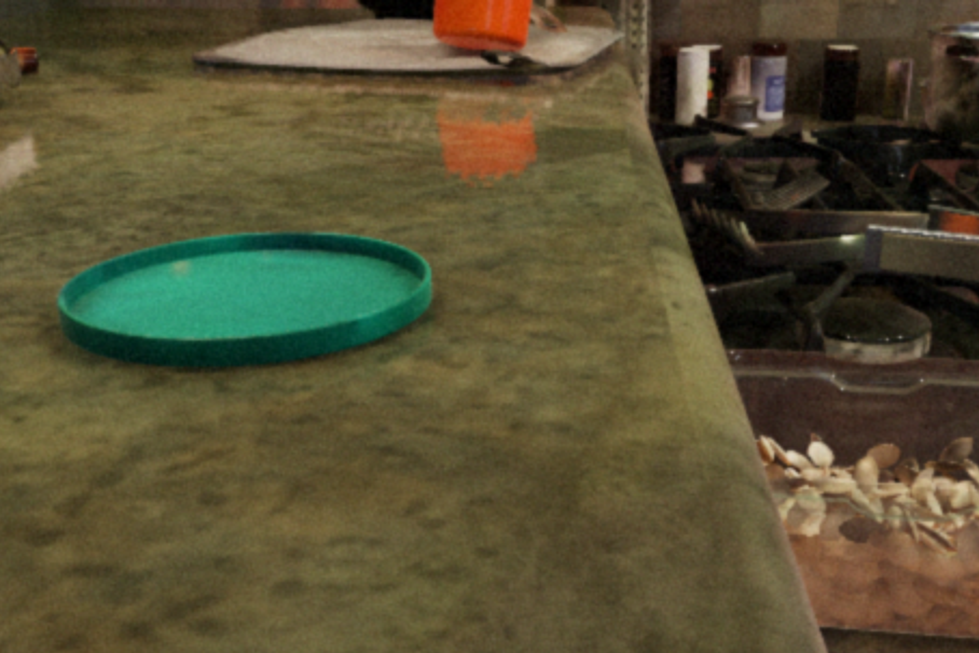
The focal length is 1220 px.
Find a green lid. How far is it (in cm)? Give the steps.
Location: (246, 313)
Opposite edges: (58, 308), (430, 290)
Size in the image = √((430 − 58)² + (308 − 290)²) = 372 px
Actual size ≈ 8.8 cm
Depth = focal length × actual size ÷ size in the image = 1220 × 8.8 ÷ 372 = 28.9 cm
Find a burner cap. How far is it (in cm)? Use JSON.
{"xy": [865, 313], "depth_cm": 72.1}
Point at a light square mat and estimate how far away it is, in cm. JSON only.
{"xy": [320, 44], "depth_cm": 69.6}
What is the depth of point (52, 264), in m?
0.33
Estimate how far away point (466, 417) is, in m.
0.23
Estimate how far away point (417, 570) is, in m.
0.18
